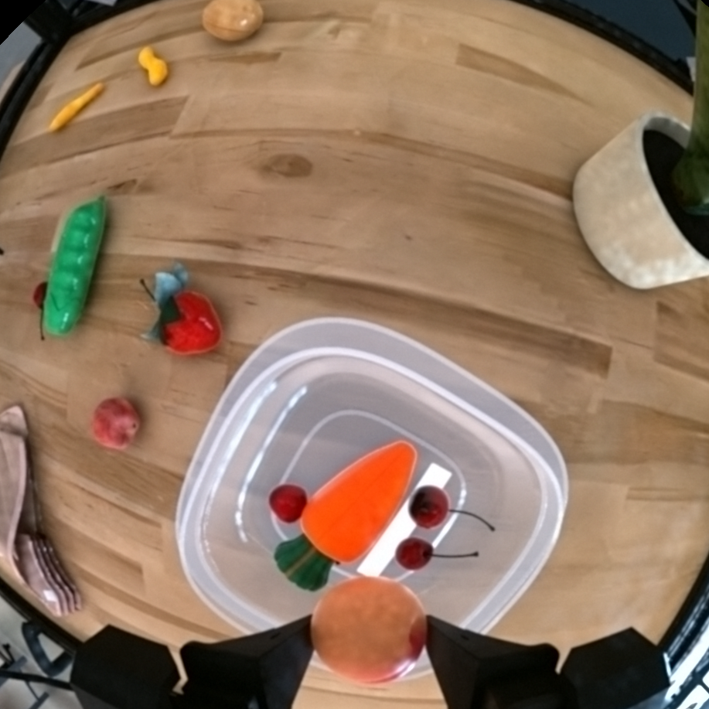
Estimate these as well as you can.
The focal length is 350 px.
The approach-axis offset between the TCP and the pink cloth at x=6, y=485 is 0.02 m.
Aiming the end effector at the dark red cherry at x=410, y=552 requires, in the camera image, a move up.
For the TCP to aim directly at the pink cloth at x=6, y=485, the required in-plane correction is 0.32 m to the left and 0.03 m up.
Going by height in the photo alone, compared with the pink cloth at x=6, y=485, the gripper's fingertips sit lower.
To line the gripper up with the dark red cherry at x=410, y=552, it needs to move 0.02 m to the right.
